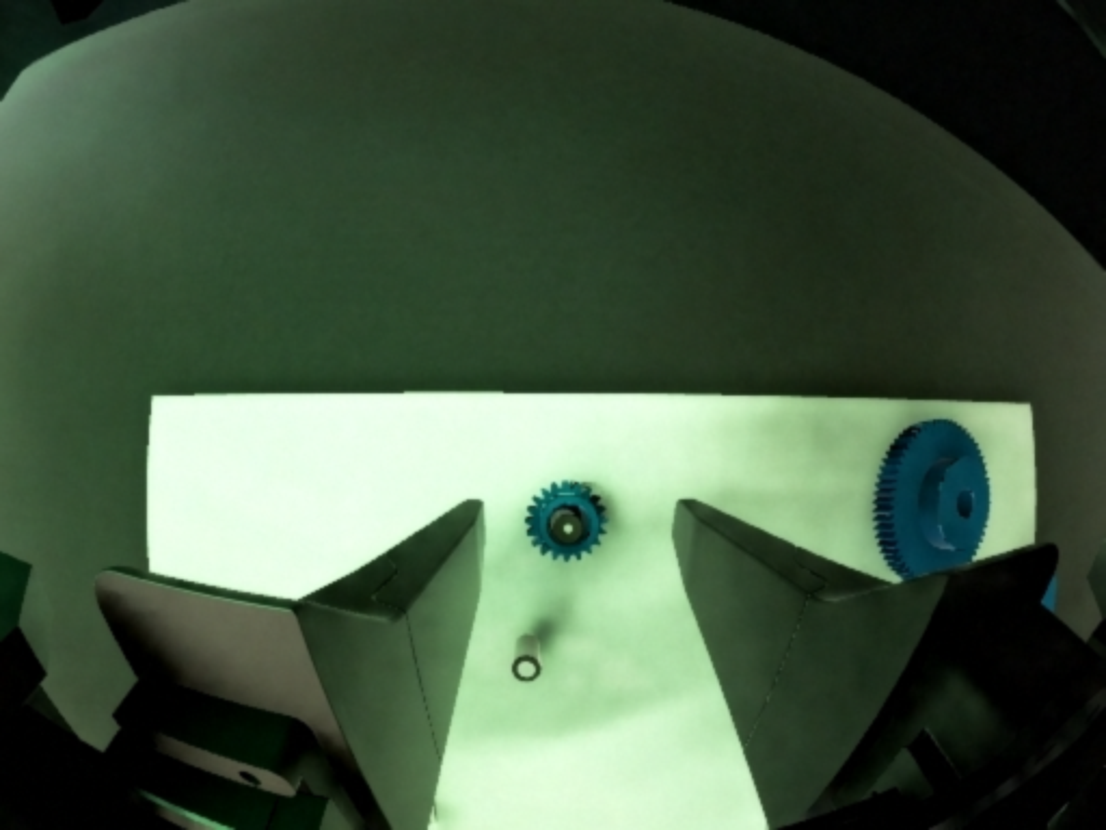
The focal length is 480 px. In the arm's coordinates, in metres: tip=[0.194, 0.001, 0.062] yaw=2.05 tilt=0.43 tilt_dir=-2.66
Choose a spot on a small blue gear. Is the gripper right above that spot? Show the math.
Small blue gear: at (590, 528)
Going straight down, the gripper lands at: (576, 518)
Error right in the picture ≈ 0.003 m
Error up in the picture ≈ -0.003 m
Picture right, in the arm's axes = (cos(yaw), sin(yaw)) = (cos(2.05), sin(2.05)) = (-0.461, 0.887)
Picture up, in the arm's axes = (-sin(yaw), cos(yaw)) = (-0.887, -0.461)
Move = error right * picture right + error up * picture up = 0.003 * (-0.461, 0.887) + (-0.003) * (-0.887, -0.461) = (0.001, 0.004) m
Goal = tip + move = (0.194, 0.001) + (0.001, 0.004) = (0.195, 0.005) m
Length of the move = sqrt(0.001^2 + 0.004^2) = 0.004 m
Lined up (within 0.02 m)? 0.004 < 0.02, so yes
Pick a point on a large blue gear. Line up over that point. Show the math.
Large blue gear: at (938, 470)
Going straight down, the gripper lands at: (576, 518)
Error right in the picture ≈ 0.127 m
Error up in the picture ≈ 0.008 m
Picture right, in the arm's axes = (cos(yaw), sin(yaw)) = (cos(2.05), sin(2.05)) = (-0.461, 0.887)
Picture up, in the arm's axes = (-sin(yaw), cos(yaw)) = (-0.887, -0.461)
Move = error right * picture right + error up * picture up = 0.127 * (-0.461, 0.887) + 0.008 * (-0.887, -0.461) = (-0.066, 0.109) m
Goal = tip + move = (0.194, 0.001) + (-0.066, 0.109) = (0.128, 0.110) m
Length of the move = sqrt((-0.066)^2 + 0.109^2) = 0.127 m
Lined up before moving (within 0.02 m)? 0.127 >= 0.02, so no
